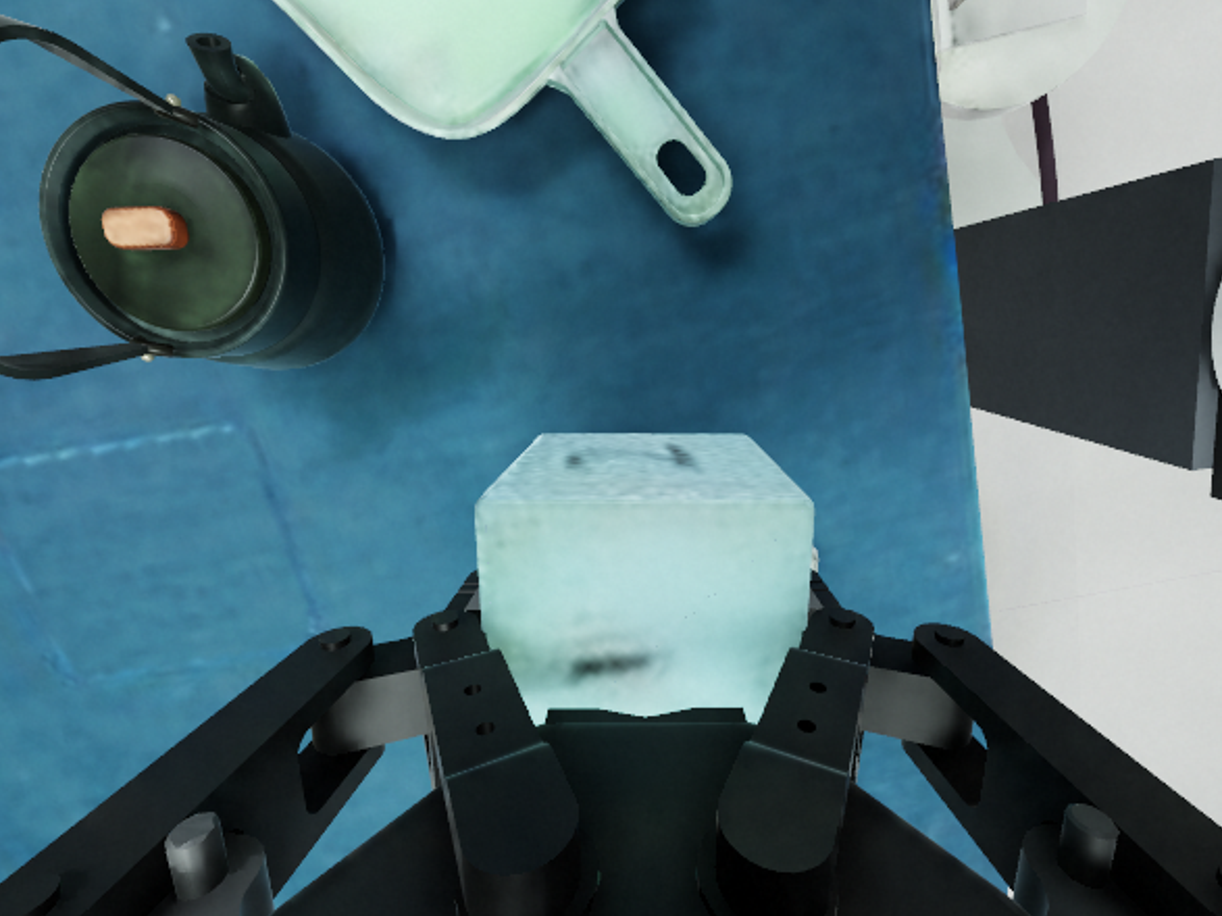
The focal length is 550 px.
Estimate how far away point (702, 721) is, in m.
0.084
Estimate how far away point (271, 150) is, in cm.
18.8
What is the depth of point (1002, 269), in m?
0.379
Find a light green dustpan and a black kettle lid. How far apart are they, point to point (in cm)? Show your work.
Light green dustpan: at (429, 36), depth ≈ 21.6 cm
Black kettle lid: at (202, 257), depth ≈ 17.8 cm
Offset in the image plane ≈ 11.6 cm
Depth offset = 21.6 - 17.8 = 3.8 cm
Total distance = √(offset in the image plane² + depth offset²) = √(11.6² + 3.8²) = 12.2 cm
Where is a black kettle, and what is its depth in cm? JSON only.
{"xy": [286, 184], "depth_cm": 18.3}
